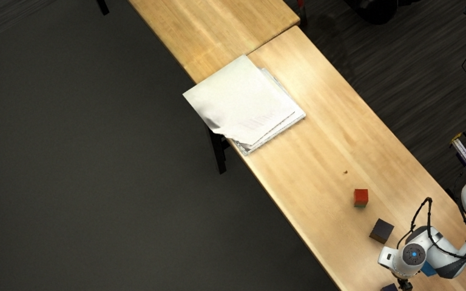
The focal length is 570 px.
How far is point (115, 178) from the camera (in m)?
3.554
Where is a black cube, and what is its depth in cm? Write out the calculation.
Position in the image: (380, 227)
Edge pixels: (373, 227), (389, 235)
Size in pixels = sqrt((389 - 373)^2 + (235 - 227)^2) = 18 px
True size: about 6.6 cm
Depth = focal length * true size / size in pixels = 570 * 6.6 / 18 = 209.0 cm
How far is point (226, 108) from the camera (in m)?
2.509
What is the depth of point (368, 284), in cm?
220.0
